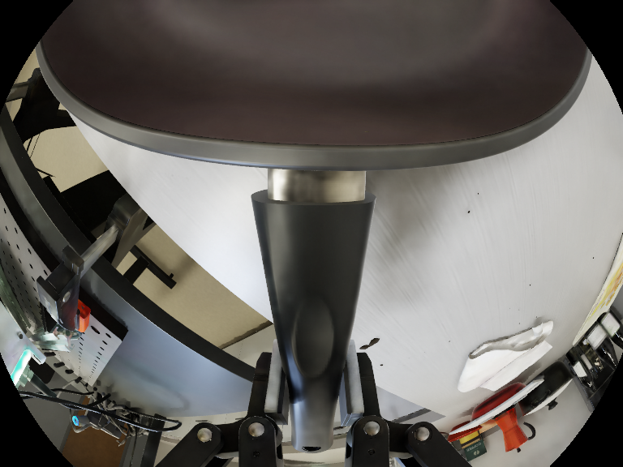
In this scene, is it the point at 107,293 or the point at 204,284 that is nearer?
the point at 107,293

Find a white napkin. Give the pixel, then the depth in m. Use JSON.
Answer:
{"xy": [529, 344], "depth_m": 0.236}

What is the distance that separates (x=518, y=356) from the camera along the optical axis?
0.224 metres

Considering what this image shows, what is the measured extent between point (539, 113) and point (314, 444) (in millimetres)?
207

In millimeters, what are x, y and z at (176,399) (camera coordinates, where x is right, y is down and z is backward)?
(-175, 215, -207)

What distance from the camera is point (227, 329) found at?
1565 mm

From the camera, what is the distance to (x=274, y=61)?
85 millimetres

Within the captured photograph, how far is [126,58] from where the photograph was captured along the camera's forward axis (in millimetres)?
64

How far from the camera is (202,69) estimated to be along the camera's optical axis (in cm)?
8.1

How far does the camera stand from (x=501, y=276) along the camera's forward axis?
0.525 feet

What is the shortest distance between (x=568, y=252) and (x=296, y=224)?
0.329 metres

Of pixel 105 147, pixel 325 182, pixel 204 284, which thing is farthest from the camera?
pixel 204 284

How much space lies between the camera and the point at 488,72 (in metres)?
0.071

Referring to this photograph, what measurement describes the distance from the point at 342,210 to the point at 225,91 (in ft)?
0.239

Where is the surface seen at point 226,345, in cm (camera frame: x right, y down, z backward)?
(-70.9, 94.0, -167.7)

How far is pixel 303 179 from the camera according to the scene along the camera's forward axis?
2.78 inches

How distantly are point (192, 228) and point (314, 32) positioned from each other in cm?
13.2
